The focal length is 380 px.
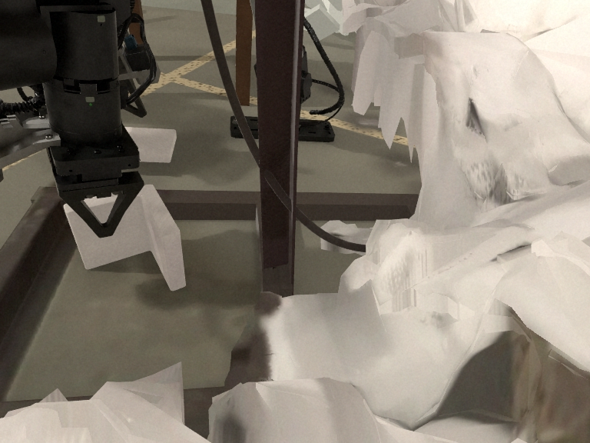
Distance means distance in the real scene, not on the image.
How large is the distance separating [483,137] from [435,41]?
14.2cm

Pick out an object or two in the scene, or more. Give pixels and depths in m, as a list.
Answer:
- black cord (217,51): 0.288 m

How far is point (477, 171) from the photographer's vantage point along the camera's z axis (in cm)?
45.4

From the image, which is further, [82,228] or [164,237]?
[82,228]

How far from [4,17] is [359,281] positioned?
0.334 m

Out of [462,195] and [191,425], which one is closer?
[191,425]

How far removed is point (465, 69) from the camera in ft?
1.518

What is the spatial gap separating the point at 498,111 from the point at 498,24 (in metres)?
0.206

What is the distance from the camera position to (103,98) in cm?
30.9

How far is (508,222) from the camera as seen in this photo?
0.406 meters

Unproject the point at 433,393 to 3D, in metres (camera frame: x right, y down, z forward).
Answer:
(0.116, 0.143, 0.315)

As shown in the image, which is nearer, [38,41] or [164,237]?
[38,41]

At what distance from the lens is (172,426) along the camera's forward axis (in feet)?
0.518

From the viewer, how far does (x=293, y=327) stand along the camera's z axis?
34.5cm

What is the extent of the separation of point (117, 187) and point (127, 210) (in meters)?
0.085

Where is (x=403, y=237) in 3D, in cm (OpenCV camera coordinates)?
(10.0, 1.4, 34.7)

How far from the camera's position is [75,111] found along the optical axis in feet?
0.998

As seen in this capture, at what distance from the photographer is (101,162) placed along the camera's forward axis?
1.033ft
